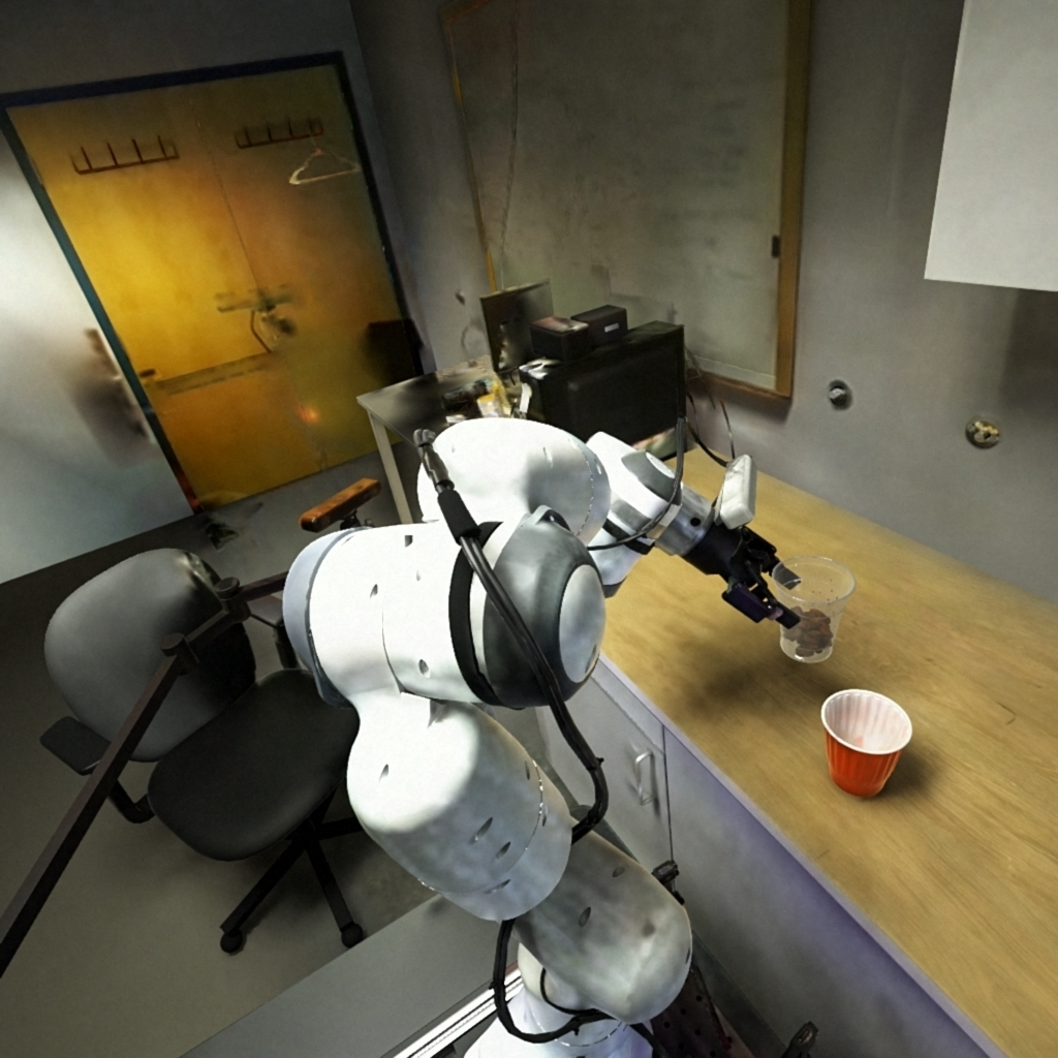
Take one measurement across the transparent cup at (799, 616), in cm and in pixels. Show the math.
Physical span ≈ 14.1 cm
Edge pixels: (786, 654), (822, 557)
Apparent span = √((822 - 786)² + (654 - 557)²) = 103 px
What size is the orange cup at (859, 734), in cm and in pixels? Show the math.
Physical span ≈ 12.9 cm
Edge pixels: (833, 780), (882, 695)
Apparent span = √((882 - 833)² + (780 - 695)²) = 98 px
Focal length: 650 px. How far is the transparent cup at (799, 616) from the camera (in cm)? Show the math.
Distance from the camera = focal length · physical span / apparent span = 650 · 14.1 / 103 = 89.0 cm
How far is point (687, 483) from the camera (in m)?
1.57
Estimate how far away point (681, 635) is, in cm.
112.6
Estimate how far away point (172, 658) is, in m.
1.03
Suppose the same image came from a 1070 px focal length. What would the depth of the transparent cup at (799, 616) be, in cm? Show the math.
Distance from the camera = focal length · physical span / apparent span = 1070 · 14.1 / 103 = 146.5 cm
